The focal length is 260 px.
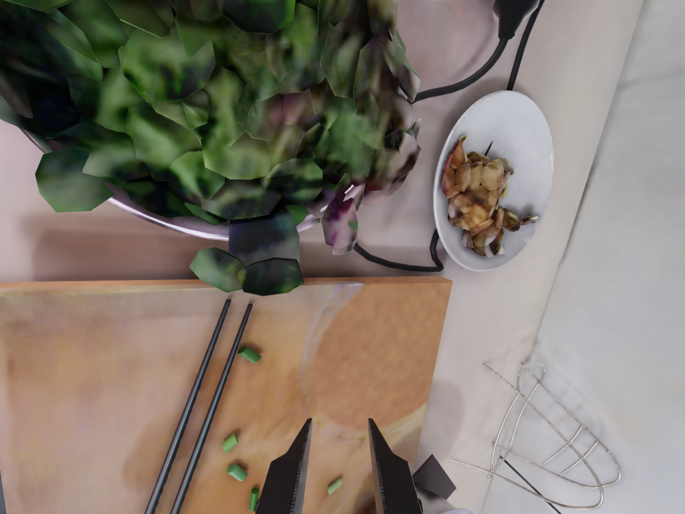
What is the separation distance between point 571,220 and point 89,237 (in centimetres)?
53.6

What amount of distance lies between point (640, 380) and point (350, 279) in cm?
39.0

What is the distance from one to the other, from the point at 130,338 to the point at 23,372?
0.047 meters

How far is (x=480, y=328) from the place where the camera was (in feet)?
1.123

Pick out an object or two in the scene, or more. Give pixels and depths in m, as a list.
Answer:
- black chopstick (226, 370): 0.172 m
- leafy greens (353, 135): 0.144 m
- cooked meat (510, 218): 0.282 m

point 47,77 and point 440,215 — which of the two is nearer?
point 47,77

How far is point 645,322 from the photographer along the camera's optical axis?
309mm

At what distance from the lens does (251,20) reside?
0.106 meters

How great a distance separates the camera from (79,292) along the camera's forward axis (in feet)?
0.442

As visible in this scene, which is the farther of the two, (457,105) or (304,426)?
(457,105)

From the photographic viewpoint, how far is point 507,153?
0.910 feet

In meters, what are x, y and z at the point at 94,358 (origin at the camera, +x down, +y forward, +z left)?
(0.057, 0.144, 0.139)

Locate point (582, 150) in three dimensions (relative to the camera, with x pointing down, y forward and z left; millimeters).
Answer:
(-143, 346, -324)

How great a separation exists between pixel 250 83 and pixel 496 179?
230 millimetres

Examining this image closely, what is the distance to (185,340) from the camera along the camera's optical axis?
162 mm

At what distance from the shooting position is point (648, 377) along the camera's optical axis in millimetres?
305

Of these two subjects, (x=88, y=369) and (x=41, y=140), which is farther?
(x=88, y=369)

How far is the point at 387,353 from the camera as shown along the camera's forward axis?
237mm
